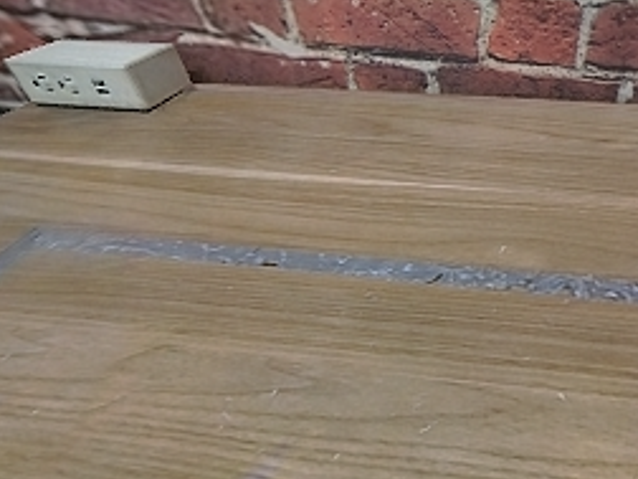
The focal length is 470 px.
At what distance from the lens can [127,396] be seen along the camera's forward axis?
0.29m

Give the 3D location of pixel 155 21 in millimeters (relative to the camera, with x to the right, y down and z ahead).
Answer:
(-140, -228, 634)

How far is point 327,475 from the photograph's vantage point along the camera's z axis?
0.710 feet

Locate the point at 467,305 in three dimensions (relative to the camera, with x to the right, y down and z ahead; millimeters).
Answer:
(90, 39, 265)

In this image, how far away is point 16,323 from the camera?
1.210ft

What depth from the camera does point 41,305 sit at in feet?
1.24

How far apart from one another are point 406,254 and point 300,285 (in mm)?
69

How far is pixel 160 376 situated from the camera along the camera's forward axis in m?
0.30

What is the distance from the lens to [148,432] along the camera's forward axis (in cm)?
27.0

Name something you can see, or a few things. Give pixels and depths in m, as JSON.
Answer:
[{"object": "white power strip", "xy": [145, 77], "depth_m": 0.592}]

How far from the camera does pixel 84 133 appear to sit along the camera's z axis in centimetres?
58.9

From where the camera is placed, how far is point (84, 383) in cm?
31.0

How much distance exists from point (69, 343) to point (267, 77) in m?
0.37
